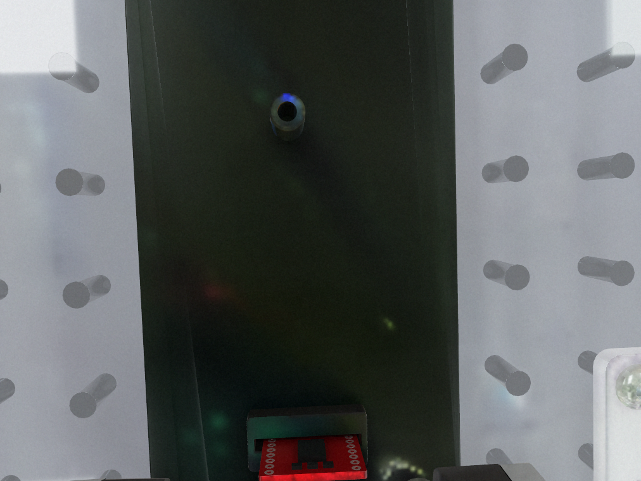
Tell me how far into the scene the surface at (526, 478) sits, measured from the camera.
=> 7.8 centimetres
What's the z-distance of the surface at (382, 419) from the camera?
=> 12.3 centimetres
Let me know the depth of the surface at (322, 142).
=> 11.8 centimetres
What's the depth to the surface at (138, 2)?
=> 11.4 centimetres
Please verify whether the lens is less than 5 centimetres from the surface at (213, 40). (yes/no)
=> no
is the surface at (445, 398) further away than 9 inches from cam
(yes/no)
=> no
